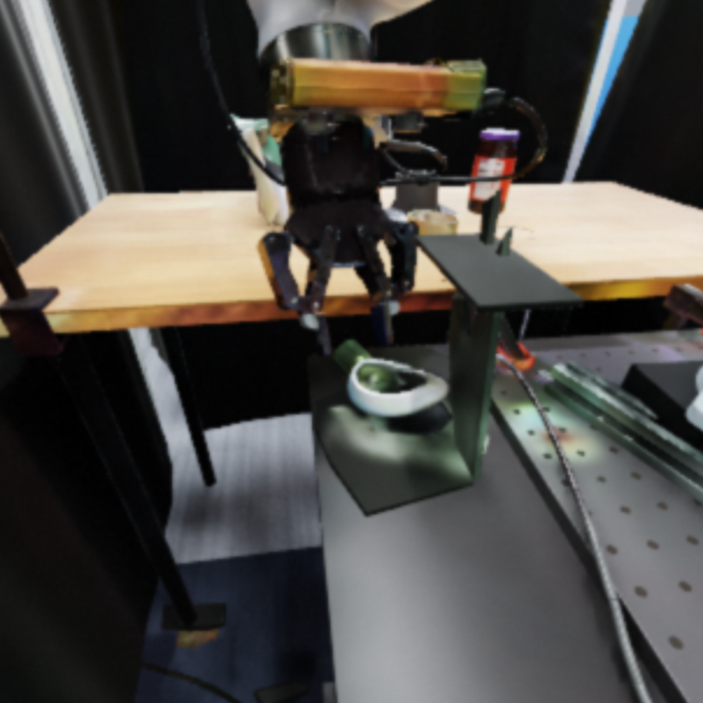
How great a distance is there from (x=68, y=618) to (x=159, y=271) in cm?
57.7

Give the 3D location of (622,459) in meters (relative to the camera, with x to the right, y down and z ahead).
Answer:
(0.190, 0.082, 0.295)

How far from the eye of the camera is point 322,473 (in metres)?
0.29

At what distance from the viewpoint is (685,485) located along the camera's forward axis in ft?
0.87

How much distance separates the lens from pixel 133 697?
2.639ft

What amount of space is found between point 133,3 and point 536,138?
103.3cm

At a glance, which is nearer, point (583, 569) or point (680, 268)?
point (583, 569)

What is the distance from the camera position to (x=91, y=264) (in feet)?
2.00

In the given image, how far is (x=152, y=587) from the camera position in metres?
1.00

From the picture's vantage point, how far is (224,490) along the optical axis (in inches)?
52.35

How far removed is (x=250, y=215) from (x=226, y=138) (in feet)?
1.54

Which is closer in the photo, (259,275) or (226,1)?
(259,275)

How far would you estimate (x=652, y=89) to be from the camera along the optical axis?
1.10m

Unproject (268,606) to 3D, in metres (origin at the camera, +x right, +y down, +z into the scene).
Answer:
(-0.213, 0.665, 0.996)

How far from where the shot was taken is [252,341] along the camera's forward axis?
1482mm

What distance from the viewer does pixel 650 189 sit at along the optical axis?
42.77 inches

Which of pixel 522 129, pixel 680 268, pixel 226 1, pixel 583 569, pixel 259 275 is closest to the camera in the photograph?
pixel 583 569

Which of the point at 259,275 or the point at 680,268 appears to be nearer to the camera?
the point at 259,275

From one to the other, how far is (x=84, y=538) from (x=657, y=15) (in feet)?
5.49

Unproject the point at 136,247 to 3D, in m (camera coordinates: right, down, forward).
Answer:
(-0.327, -0.141, 0.671)

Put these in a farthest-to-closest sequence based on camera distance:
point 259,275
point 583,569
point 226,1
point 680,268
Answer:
point 226,1 → point 680,268 → point 259,275 → point 583,569

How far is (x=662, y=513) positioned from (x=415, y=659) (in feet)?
0.59

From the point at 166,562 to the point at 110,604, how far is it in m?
0.13
